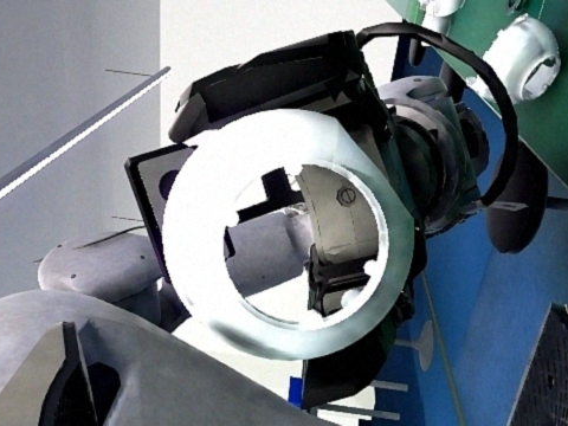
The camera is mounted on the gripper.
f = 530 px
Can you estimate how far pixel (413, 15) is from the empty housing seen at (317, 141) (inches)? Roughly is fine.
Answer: From the empty housing seen at (317, 141) to pixel (413, 15) it is 48 inches.
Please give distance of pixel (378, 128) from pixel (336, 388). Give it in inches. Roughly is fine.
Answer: A straight line from pixel (378, 128) to pixel (336, 388) would be 4 inches long.
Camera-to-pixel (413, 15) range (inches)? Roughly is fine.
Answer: Pixel (413, 15) appears at a camera distance of 49 inches.
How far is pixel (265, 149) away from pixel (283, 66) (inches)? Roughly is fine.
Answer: The distance separating pixel (265, 149) and pixel (283, 66) is roughly 1 inch.
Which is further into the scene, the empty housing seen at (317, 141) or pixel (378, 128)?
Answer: Comparing the empty housing seen at (317, 141) with pixel (378, 128), the object at greater depth is pixel (378, 128).
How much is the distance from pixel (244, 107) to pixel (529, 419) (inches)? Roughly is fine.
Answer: Taking depth into account, pixel (244, 107) and pixel (529, 419) are 4 inches apart.
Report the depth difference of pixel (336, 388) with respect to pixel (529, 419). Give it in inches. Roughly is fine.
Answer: The depth of pixel (336, 388) minus the depth of pixel (529, 419) comes out to 2 inches.
